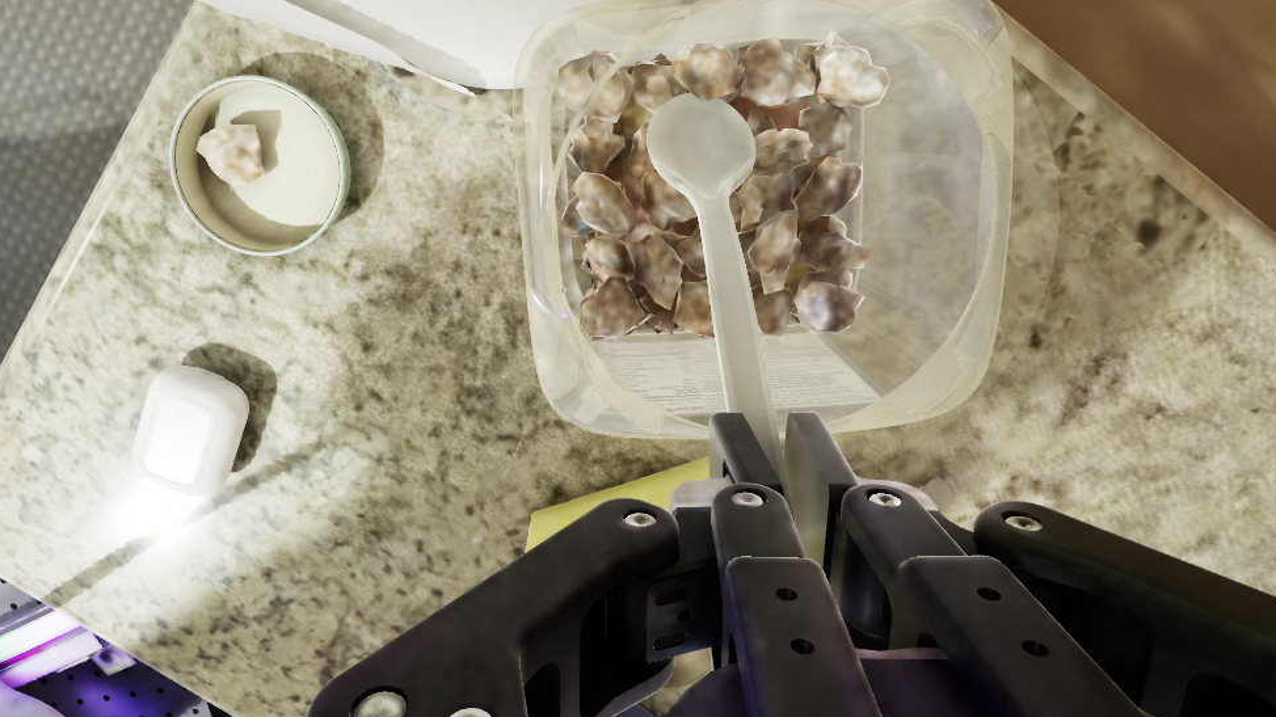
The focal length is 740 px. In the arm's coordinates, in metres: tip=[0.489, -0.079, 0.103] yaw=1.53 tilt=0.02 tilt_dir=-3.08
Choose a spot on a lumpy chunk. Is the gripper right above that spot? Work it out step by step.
Lumpy chunk: pixel (787, 71)
Spot straight below the gripper: (698, 330)
Offset right in the picture ~ 0.028 m
Offset up in the picture ~ 0.090 m
Picture right, in the arm's axes = (cos(yaw), sin(yaw)) = (cos(1.53), sin(1.53)) = (0.041, 0.999)
Picture up, in the arm's axes = (-sin(yaw), cos(yaw)) = (-0.999, 0.041)
Move = offset right * picture right + offset up * picture up = 0.028 * (0.041, 0.999) + 0.090 * (-0.999, 0.041) = (-0.089, 0.032) m
New position = tip + move = (0.489, -0.079) + (-0.089, 0.032) = (0.400, -0.047) m
Distance to move = sqrt((-0.089)**2 + 0.032**2) = 0.095 m
Lined up (within 0.02 m)? 0.095 >= 0.02, so no
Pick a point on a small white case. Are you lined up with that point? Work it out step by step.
Small white case: pixel (199, 408)
Spot straight below the gripper: (698, 330)
Offset right in the picture ~ -0.216 m
Offset up in the picture ~ -0.048 m
Picture right, in the arm's axes = (cos(yaw), sin(yaw)) = (cos(1.53), sin(1.53)) = (0.041, 0.999)
Picture up, in the arm's axes = (-sin(yaw), cos(yaw)) = (-0.999, 0.041)
Move = offset right * picture right + offset up * picture up = -0.216 * (0.041, 0.999) + (-0.048) * (-0.999, 0.041) = (0.039, -0.218) m
New position = tip + move = (0.489, -0.079) + (0.039, -0.218) = (0.528, -0.297) m
Distance to move = sqrt(0.039**2 + (-0.218)**2) = 0.221 m
Lined up (within 0.02 m)? 0.221 >= 0.02, so no
